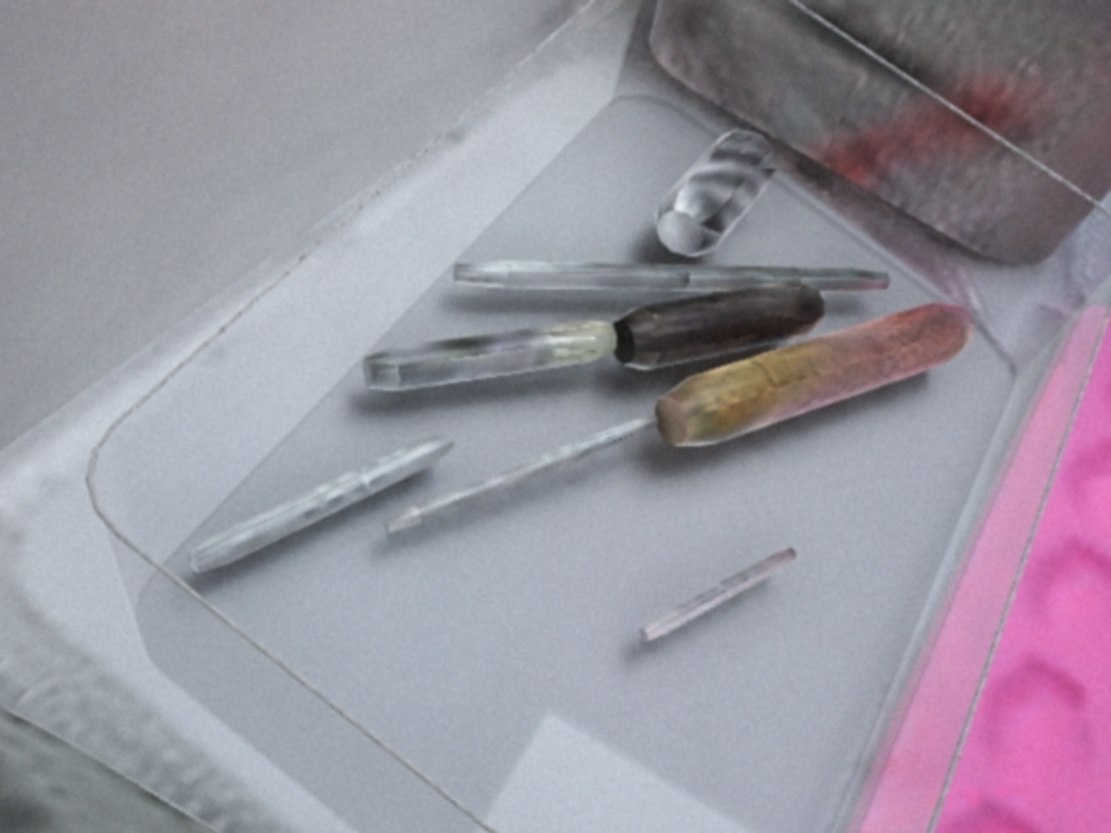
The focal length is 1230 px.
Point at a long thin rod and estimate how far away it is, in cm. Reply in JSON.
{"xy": [721, 280], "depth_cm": 23.0}
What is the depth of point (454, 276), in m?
0.216
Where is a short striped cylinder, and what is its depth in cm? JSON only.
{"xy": [702, 217], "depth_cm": 22.8}
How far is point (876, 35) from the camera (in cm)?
25.1
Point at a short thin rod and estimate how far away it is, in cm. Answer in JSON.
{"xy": [788, 556], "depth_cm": 19.3}
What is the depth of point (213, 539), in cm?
16.8
